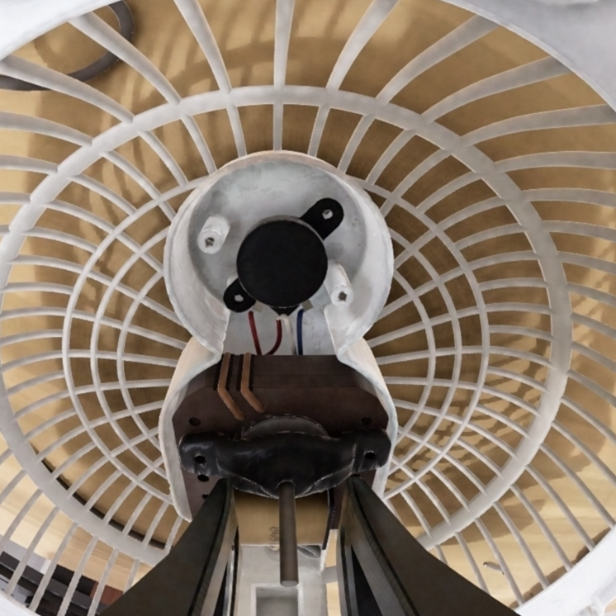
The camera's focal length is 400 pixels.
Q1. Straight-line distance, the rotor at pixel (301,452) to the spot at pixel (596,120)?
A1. Approx. 0.090 metres

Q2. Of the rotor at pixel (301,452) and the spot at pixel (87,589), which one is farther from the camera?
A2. The spot at pixel (87,589)

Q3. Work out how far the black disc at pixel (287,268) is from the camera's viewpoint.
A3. Approx. 0.099 metres

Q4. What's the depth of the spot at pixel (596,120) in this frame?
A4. Approx. 0.041 metres

